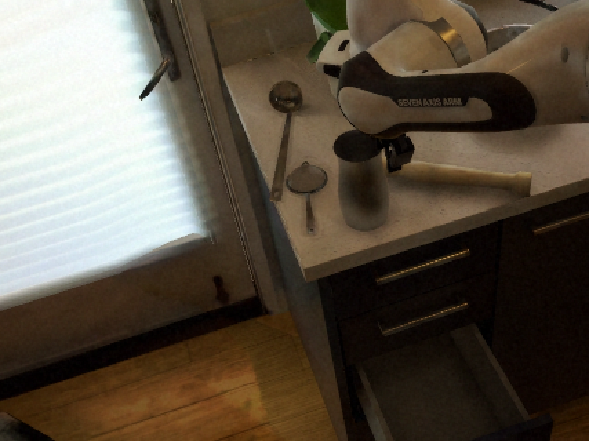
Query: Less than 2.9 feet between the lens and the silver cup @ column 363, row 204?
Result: no
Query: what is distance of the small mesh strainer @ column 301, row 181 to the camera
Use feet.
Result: about 4.5 feet
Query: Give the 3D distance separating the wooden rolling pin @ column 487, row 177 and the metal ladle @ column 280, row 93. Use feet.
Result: about 1.5 feet
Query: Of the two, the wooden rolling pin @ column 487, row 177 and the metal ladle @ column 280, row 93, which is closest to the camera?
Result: the wooden rolling pin
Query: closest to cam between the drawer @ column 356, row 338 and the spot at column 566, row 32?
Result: the spot at column 566, row 32
